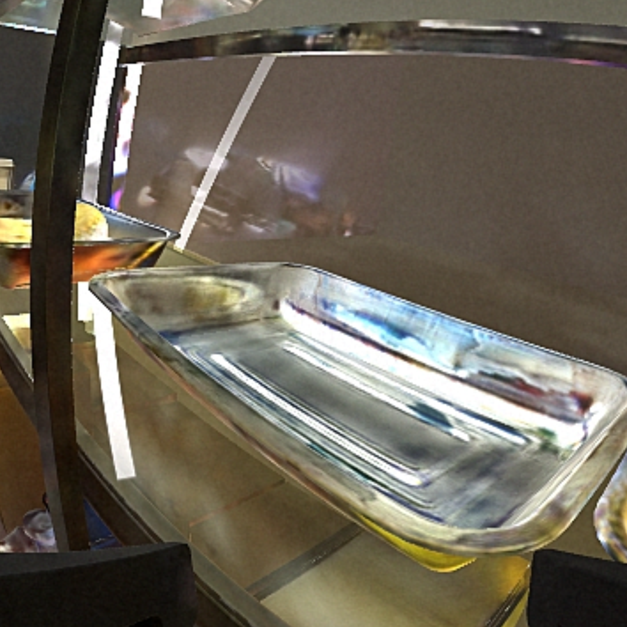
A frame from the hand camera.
**Which is nearer to the camera, would you say: the empty tray at column 505, row 448 or the spot at pixel column 321, row 286?**
The nearer to the camera, of the empty tray at column 505, row 448 and the spot at pixel column 321, row 286, is the empty tray at column 505, row 448.

**Who's closer to the camera, the spot at pixel column 381, row 425 or the spot at pixel column 298, row 273?**
Between the spot at pixel column 381, row 425 and the spot at pixel column 298, row 273, the one that comes first in depth is the spot at pixel column 381, row 425.

**Is the spot at pixel column 239, row 293 nearer the camera than the spot at pixel column 410, row 491, or is it the reverse?**
In the depth comparison of the spot at pixel column 239, row 293 and the spot at pixel column 410, row 491, the closer one is the spot at pixel column 410, row 491.

**Looking at this photo, what's the depth of the spot at pixel column 376, row 484? In cm, please.**
The camera sees the spot at pixel column 376, row 484 at a depth of 21.7 cm.

**Estimate the distance between the camera and the spot at pixel column 78, row 234. In cm, please.**
From the viewpoint of this photo, the spot at pixel column 78, row 234 is 42.8 cm away.

